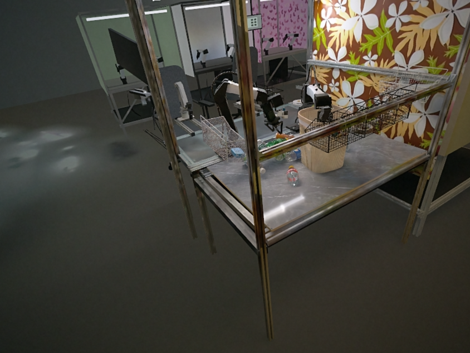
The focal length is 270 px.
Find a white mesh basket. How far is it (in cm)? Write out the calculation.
Location: (220, 154)
Edges: (201, 115), (244, 162)
Size in the image = √((244 - 201)² + (162 - 115)²) = 64 px
True size ≈ 28.6 cm
Distance = focal length × true size / size in the image = 270 × 28.6 / 64 = 120.7 cm
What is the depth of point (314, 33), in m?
1.977
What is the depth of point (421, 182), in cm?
166.0
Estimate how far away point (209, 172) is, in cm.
162.1
